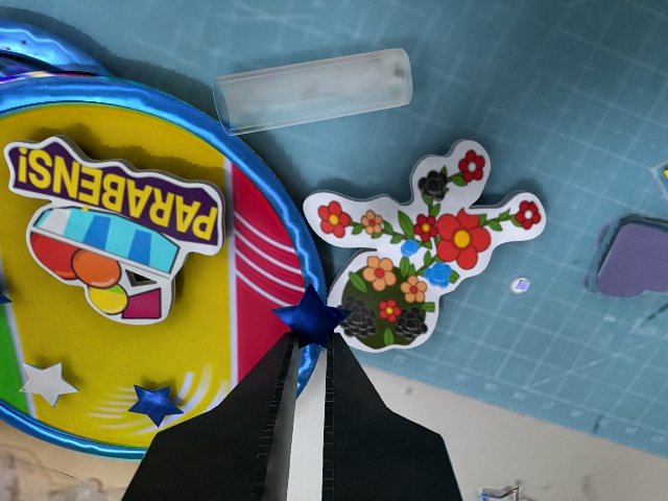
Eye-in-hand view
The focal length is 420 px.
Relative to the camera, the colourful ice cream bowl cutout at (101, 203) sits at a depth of 0.097 m.
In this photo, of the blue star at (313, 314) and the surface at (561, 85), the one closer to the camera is the blue star at (313, 314).
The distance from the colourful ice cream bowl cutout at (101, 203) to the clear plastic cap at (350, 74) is 0.063 m.
